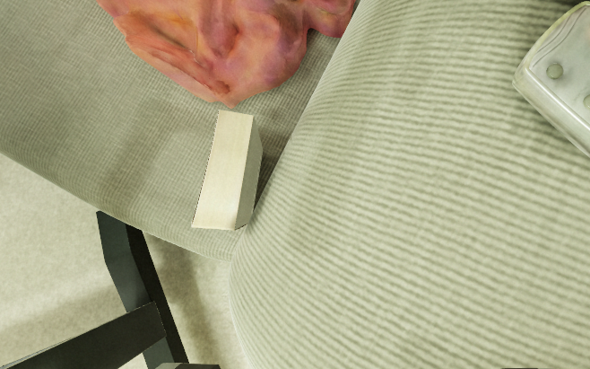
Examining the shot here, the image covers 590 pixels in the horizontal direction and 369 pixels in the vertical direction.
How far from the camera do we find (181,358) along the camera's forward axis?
2.601 feet

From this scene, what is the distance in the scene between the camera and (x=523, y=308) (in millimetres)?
118

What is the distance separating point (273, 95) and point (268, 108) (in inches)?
0.81

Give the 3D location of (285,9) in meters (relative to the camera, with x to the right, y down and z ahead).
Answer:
(-0.001, -0.243, 0.410)

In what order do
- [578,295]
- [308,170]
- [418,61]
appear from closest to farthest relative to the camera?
[578,295]
[418,61]
[308,170]

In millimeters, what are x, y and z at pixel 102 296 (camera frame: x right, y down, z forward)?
(-502, 315, 956)

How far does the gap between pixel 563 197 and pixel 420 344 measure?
4.17 inches

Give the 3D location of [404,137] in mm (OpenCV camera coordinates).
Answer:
(69, -28, 160)

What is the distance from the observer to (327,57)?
1.428ft

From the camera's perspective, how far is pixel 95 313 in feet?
3.138

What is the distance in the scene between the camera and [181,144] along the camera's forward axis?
475 mm

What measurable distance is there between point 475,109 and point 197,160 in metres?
0.401

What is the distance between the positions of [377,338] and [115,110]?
50.0 cm

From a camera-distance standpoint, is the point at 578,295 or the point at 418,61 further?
the point at 418,61

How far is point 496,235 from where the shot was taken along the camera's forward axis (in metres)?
0.126

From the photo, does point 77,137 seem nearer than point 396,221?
No

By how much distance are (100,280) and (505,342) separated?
1.059 meters

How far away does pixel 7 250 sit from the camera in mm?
1035

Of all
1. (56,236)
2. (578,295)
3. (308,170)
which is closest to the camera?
(578,295)

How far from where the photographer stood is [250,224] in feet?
0.974

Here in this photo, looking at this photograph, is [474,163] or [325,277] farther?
[325,277]

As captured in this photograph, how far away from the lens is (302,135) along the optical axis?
0.834ft

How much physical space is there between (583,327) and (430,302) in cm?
7.4
